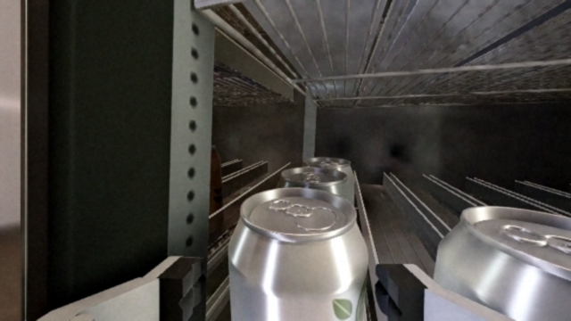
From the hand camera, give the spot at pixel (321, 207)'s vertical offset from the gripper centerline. Move 2.6 centimetres up.
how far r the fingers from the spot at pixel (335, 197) My estimate: 4.5 centimetres.
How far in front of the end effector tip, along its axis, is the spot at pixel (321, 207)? Around 1.5 centimetres forward.
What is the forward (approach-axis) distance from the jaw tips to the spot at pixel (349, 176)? 11.5 centimetres forward.
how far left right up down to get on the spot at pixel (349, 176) 5.9 centimetres to the right and 3.1 centimetres up should do it.
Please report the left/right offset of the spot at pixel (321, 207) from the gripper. For the spot at pixel (321, 207): 1.6 centimetres to the right.
